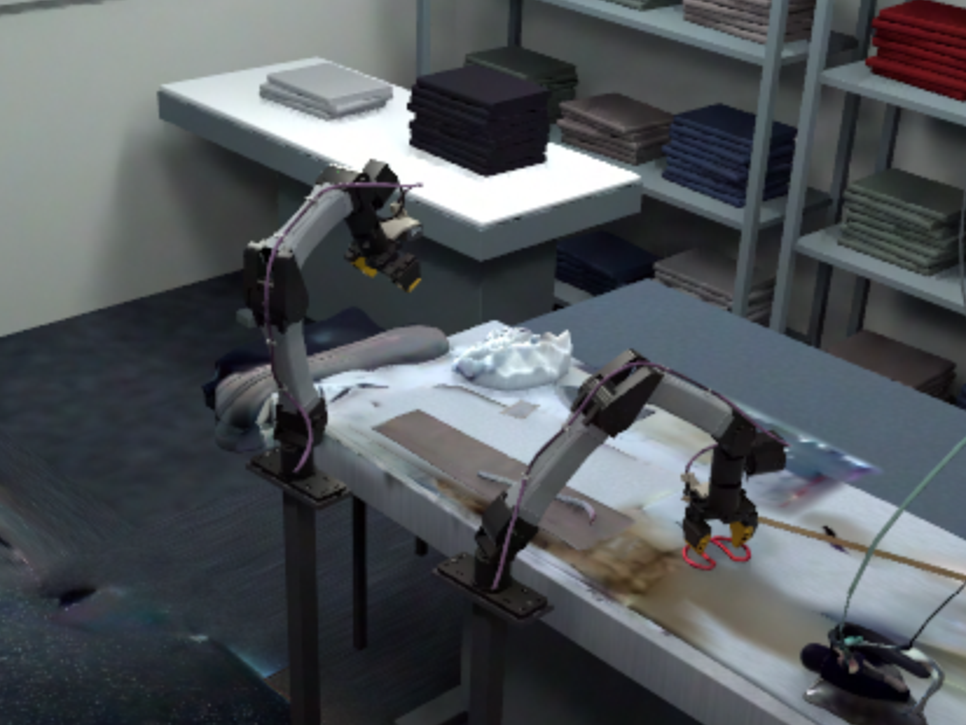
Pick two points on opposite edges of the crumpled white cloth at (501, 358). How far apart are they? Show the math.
Actual span ≈ 24.9 cm
Endpoints: (454, 358), (570, 358)
Span in the image = 570 − 454 = 116 px
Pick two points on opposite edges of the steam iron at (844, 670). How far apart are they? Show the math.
Actual span ≈ 21.8 cm
Endpoints: (800, 652), (925, 703)
Span in the image = √((925 − 800)² + (703 − 652)²) = 135 px
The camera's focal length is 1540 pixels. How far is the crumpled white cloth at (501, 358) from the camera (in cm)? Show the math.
Distance from the camera = focal length × actual span ÷ span in the image = 1540 × 24.9 ÷ 116 = 330.6 cm
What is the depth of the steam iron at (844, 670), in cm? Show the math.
Distance from the camera = focal length × actual span ÷ span in the image = 1540 × 21.8 ÷ 135 = 248.7 cm
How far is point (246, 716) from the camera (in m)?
3.490
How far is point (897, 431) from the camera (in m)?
3.216
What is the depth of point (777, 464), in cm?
265.6
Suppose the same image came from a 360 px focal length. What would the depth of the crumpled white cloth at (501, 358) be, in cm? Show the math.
Distance from the camera = focal length × actual span ÷ span in the image = 360 × 24.9 ÷ 116 = 77.3 cm
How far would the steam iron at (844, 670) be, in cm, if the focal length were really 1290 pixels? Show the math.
Distance from the camera = focal length × actual span ÷ span in the image = 1290 × 21.8 ÷ 135 = 208.3 cm
